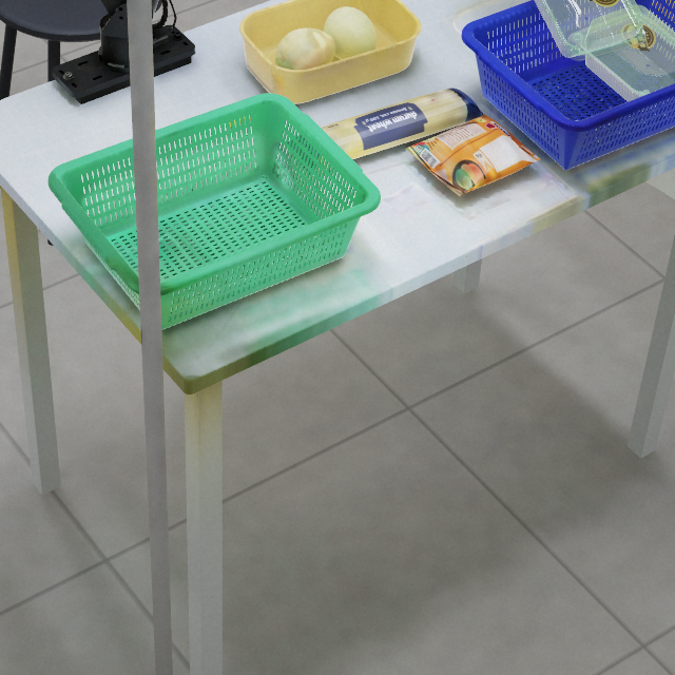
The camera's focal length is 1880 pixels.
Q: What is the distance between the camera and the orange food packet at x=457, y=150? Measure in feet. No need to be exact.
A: ~8 feet
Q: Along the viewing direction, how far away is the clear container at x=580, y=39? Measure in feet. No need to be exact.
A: ~8 feet
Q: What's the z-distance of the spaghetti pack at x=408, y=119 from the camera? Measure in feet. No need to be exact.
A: ~8 feet
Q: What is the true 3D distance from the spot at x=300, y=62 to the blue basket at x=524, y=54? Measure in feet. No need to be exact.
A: ~1 foot
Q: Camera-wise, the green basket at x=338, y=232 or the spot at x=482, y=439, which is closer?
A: the green basket at x=338, y=232
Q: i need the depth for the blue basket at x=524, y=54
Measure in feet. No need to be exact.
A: ~9 feet
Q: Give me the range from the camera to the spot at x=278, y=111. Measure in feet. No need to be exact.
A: ~8 feet
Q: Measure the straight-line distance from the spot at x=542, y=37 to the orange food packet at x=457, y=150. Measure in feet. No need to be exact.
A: ~1 foot
